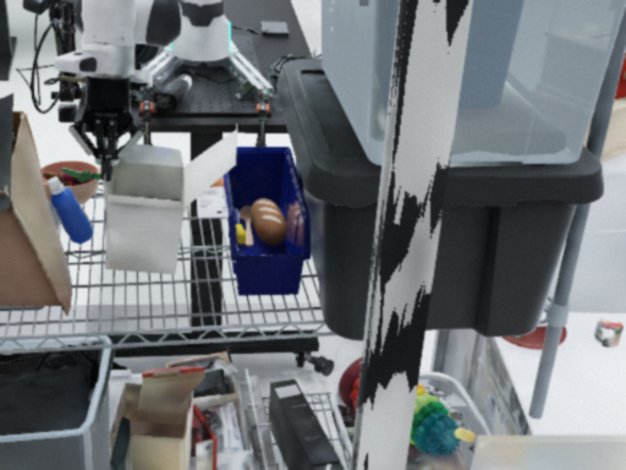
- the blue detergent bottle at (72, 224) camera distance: 5.3 ft
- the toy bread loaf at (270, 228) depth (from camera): 5.4 ft
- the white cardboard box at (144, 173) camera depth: 5.3 ft
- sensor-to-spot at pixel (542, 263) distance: 4.5 ft
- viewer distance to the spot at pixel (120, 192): 5.4 ft
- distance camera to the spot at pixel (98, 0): 4.8 ft
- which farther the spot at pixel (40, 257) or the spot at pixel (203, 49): The spot at pixel (203, 49)
